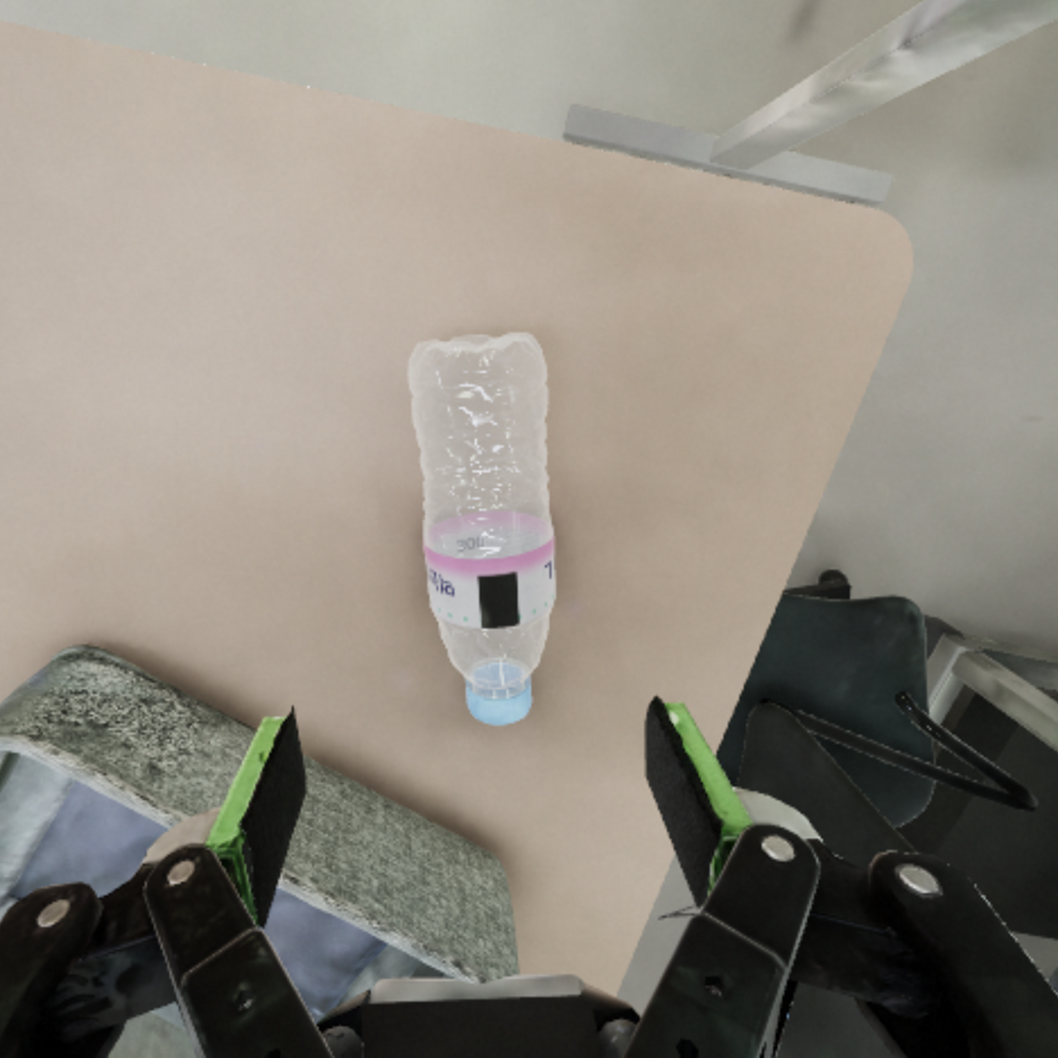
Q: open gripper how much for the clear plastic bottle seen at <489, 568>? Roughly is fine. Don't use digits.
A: five centimetres
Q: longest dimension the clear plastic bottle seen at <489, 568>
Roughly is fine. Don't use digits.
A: fifteen centimetres
